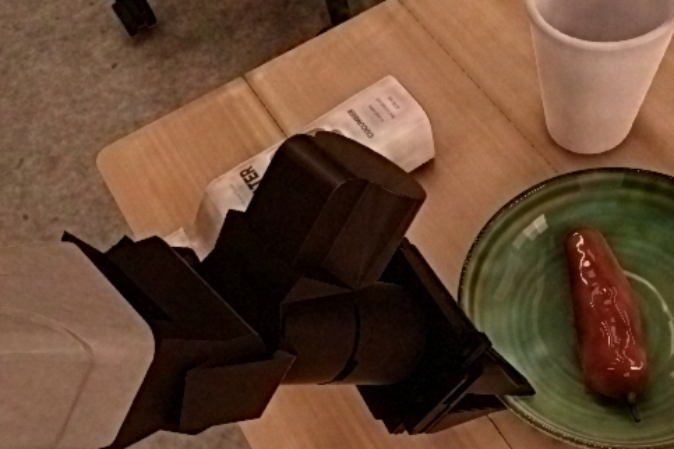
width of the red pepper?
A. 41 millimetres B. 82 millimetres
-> A. 41 millimetres
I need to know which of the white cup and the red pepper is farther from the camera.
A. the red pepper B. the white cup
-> B. the white cup
